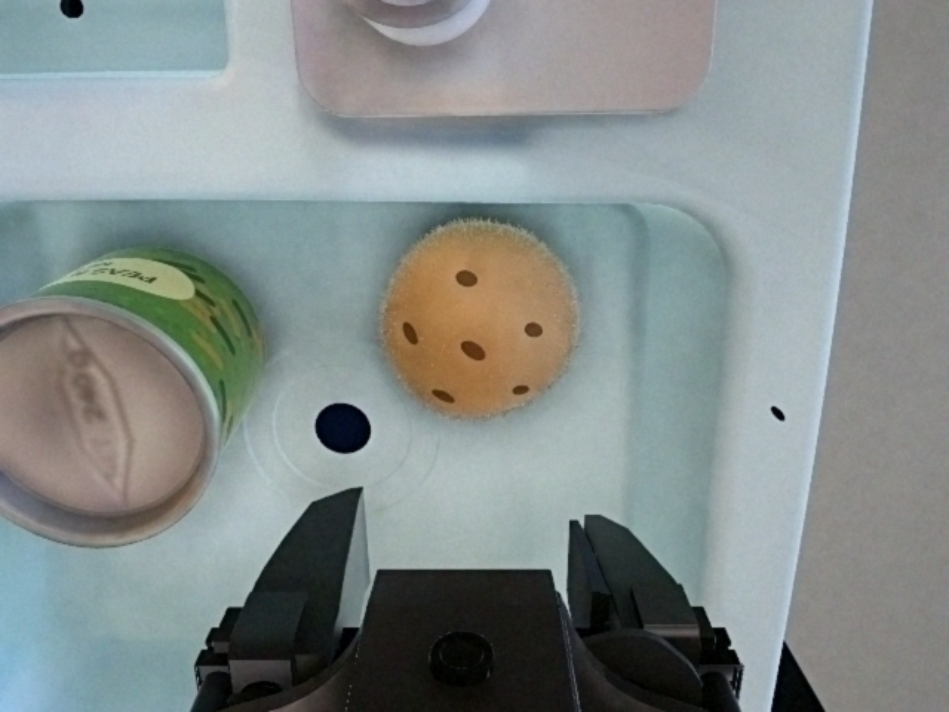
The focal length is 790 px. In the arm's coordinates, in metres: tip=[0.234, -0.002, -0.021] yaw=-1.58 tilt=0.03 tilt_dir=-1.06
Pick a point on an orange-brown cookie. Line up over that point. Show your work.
Orange-brown cookie: at (507, 309)
Spot straight below the gripper: (464, 423)
Offset right in the picture: about 0.012 m
Offset up in the picture: about 0.047 m
Picture right, in the arm's axes = (cos(yaw), sin(yaw)) = (cos(-1.58), sin(-1.58)) = (-0.009, -1.000)
Picture up, in the arm's axes = (-sin(yaw), cos(yaw)) = (1.000, -0.009)
Move = offset right * picture right + offset up * picture up = 0.012 * (-0.009, -1.000) + 0.047 * (1.000, -0.009) = (0.047, -0.012) m
New position = tip + move = (0.234, -0.002) + (0.047, -0.012) = (0.281, -0.014) m
Length of the move = sqrt(0.047^2 + (-0.012)^2) = 0.049 m
Lined up before the move (within 0.02 m)? 0.049 >= 0.02, so no
